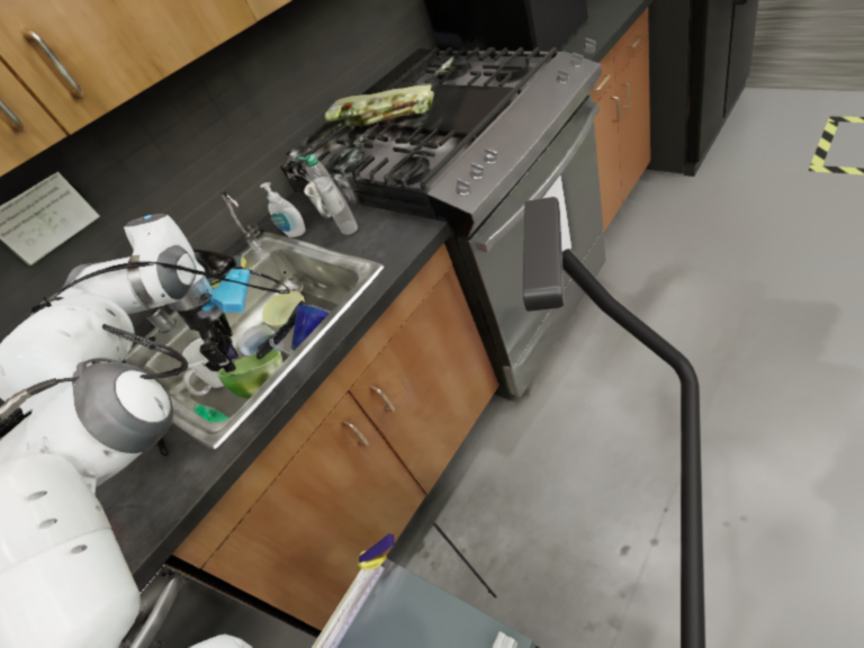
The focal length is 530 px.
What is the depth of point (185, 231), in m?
1.430
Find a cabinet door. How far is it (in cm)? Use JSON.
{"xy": [452, 366], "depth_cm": 161.7}
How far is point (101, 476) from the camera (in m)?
0.594
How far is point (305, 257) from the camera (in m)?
1.422
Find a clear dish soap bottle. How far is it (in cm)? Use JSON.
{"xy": [316, 170], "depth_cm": 130.2}
